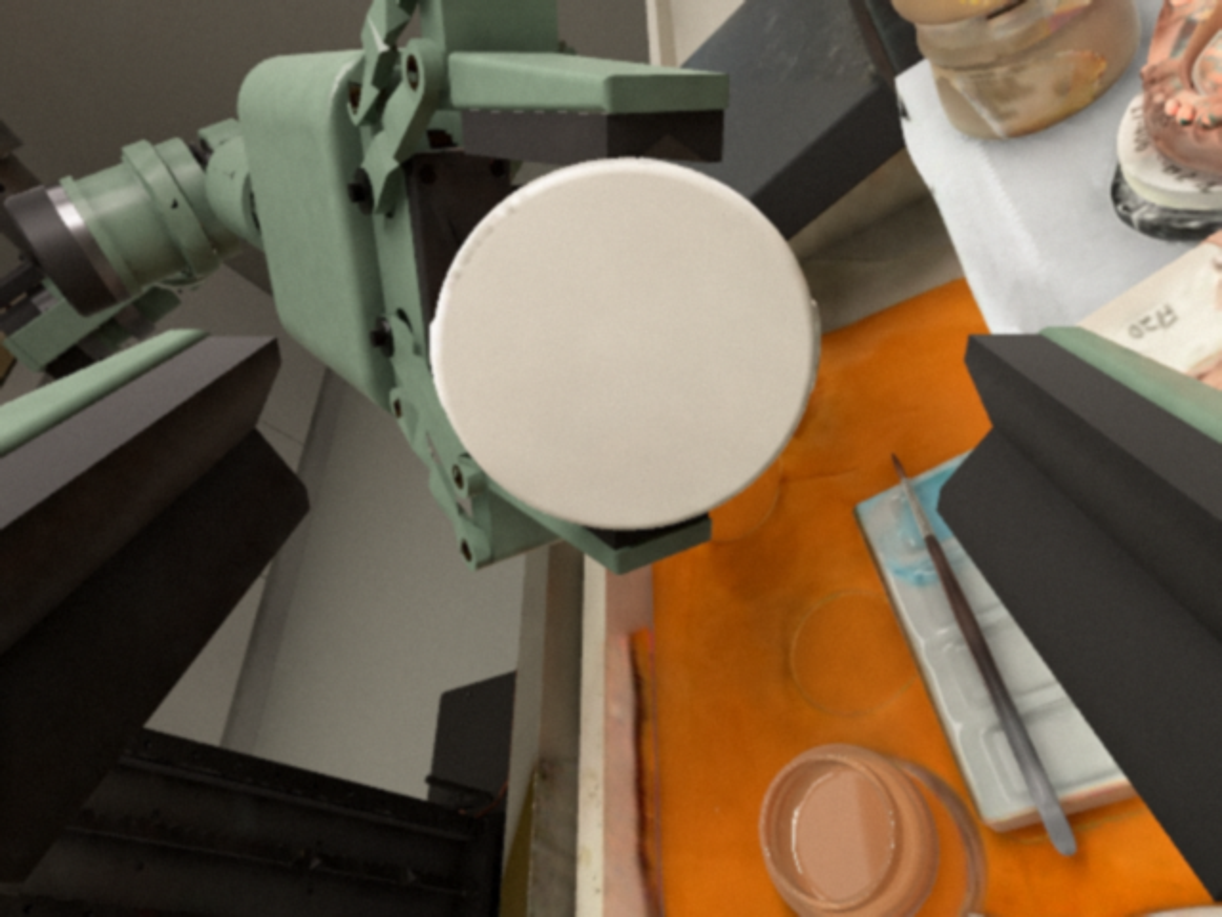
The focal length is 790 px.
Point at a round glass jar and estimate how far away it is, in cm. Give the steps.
Location: (831, 830)
Edge pixels: (759, 830), (937, 830)
Apparent span = 937 − 759 = 178 px
True span ≈ 7.4 cm
Distance = focal length × true span ÷ apparent span = 790 × 7.4 ÷ 178 = 32.8 cm
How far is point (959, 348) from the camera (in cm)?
45.7
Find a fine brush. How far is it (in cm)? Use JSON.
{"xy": [1028, 759], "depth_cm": 31.3}
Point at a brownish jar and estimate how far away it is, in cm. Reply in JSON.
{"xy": [1075, 65], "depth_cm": 25.1}
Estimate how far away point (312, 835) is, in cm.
75.7
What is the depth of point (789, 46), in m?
0.436
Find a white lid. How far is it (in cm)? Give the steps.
Location: (652, 386)
Edge pixels: (491, 210), (758, 477)
Apparent span = √((758 − 491)² + (477 − 210)²) = 378 px
True span ≈ 5.7 cm
Distance = focal length × true span ÷ apparent span = 790 × 5.7 ÷ 378 = 11.9 cm
